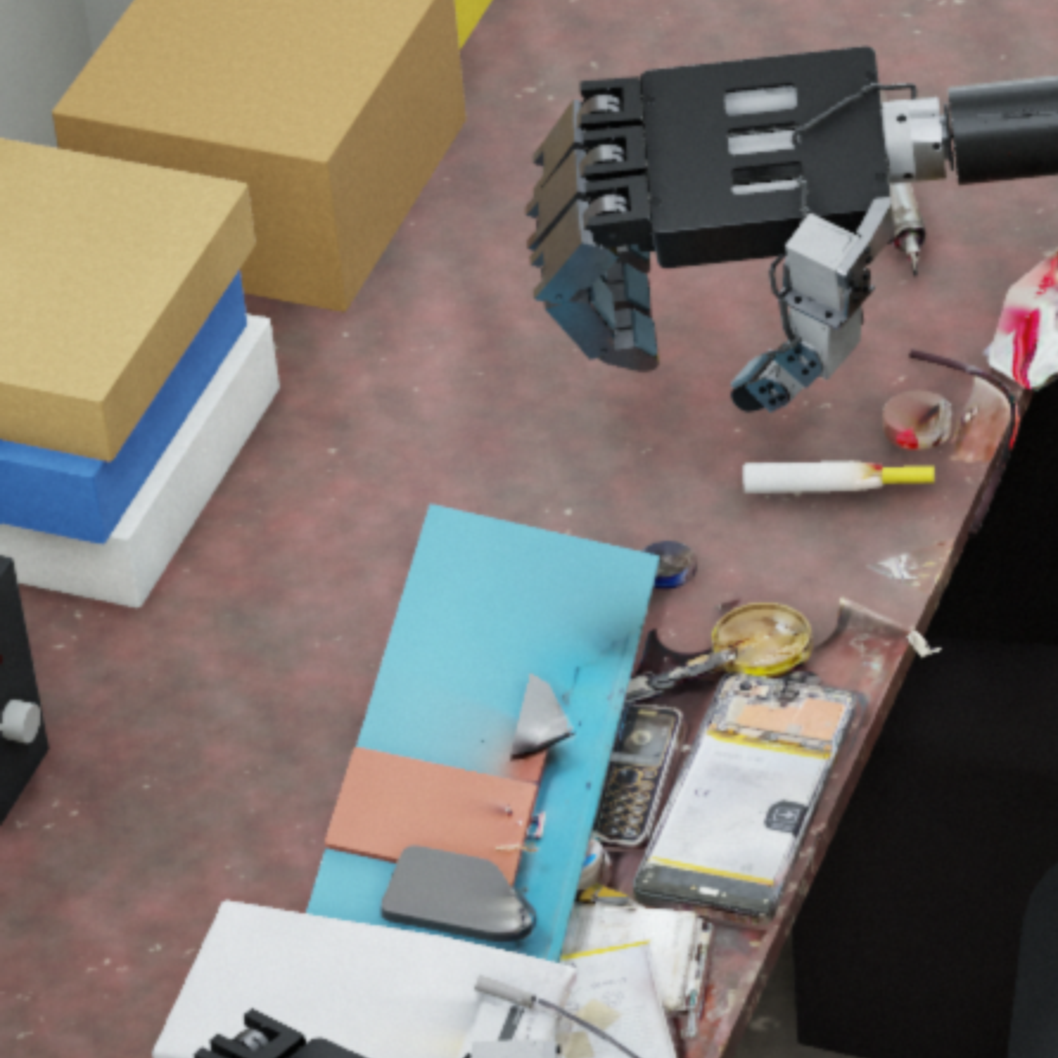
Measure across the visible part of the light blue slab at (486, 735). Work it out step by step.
True size ≈ 12.5 cm
Opposite edges: (367, 706), (607, 766)
Size in the image = √((607 - 367)² + (766 - 706)²) = 247 px
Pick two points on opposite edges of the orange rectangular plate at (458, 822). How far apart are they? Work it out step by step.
True size ≈ 9.5 cm
Opposite edges: (339, 797), (526, 837)
Size in the image = √((526 - 339)² + (837 - 797)²) = 191 px
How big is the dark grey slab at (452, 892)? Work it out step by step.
True size ≈ 6.7 cm
Opposite edges: (389, 880), (524, 907)
Size in the image = √((524 - 389)² + (907 - 880)²) = 138 px
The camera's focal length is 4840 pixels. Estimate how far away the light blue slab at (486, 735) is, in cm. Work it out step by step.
Depth = focal length · true size / size in the image = 4840 · 12.5 / 247 = 244.9 cm
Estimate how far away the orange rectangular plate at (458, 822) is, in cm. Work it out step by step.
Depth = focal length · true size / size in the image = 4840 · 9.5 / 191 = 240.7 cm
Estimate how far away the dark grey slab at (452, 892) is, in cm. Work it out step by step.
Depth = focal length · true size / size in the image = 4840 · 6.7 / 138 = 235.0 cm
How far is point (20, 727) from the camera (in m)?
2.43
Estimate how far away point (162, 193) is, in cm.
262.5
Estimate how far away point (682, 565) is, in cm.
257.6
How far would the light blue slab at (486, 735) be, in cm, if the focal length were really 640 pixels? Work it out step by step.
Depth = focal length · true size / size in the image = 640 · 12.5 / 247 = 32.4 cm
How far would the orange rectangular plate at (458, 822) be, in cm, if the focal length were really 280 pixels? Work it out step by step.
Depth = focal length · true size / size in the image = 280 · 9.5 / 191 = 13.9 cm
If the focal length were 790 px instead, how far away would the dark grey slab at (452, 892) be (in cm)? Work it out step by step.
Depth = focal length · true size / size in the image = 790 · 6.7 / 138 = 38.4 cm
